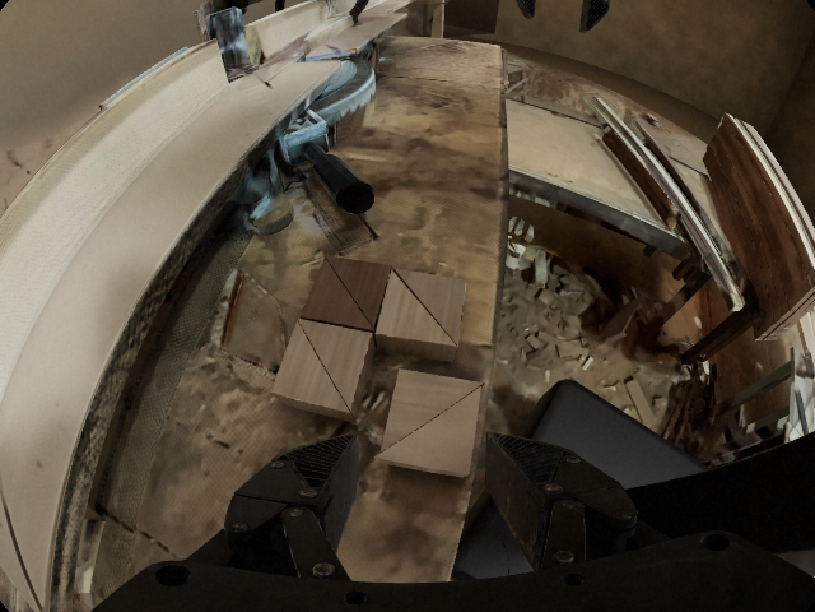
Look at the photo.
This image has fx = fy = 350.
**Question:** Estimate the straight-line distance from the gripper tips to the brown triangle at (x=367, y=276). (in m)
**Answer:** Around 0.125 m to the brown triangle at (x=367, y=276).

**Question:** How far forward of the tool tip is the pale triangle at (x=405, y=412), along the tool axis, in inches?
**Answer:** It's 1.3 in.

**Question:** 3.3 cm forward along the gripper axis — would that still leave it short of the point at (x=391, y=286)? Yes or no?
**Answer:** Yes

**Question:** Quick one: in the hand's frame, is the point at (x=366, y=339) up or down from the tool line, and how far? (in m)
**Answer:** Go 0.054 m up.

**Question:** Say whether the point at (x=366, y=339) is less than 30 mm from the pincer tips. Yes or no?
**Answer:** No

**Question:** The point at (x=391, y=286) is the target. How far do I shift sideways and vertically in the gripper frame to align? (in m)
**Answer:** Go 0.017 m left and 0.088 m up.

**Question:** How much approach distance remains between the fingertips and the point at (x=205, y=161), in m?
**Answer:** Estimated 0.057 m.

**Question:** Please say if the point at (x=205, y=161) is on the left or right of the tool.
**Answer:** From what I can see, left.

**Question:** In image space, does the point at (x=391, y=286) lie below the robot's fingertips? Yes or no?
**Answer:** No.

